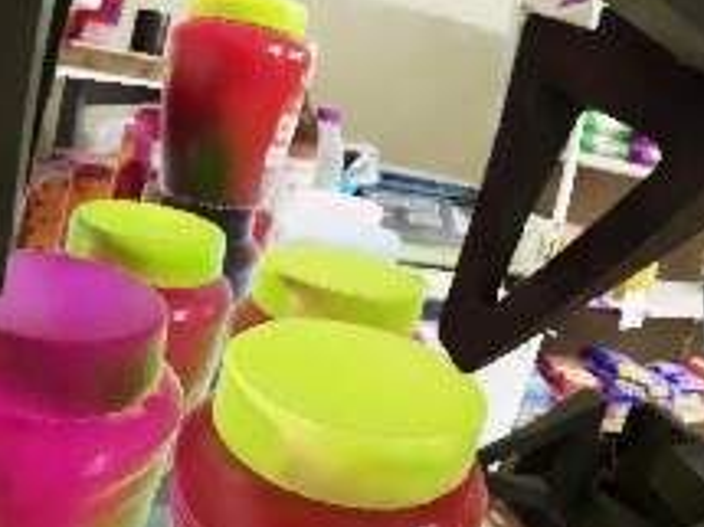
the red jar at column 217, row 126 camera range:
359 millimetres
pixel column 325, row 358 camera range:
192 millimetres
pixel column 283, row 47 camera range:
360 millimetres
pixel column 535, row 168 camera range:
123 millimetres
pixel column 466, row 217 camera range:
1105 millimetres
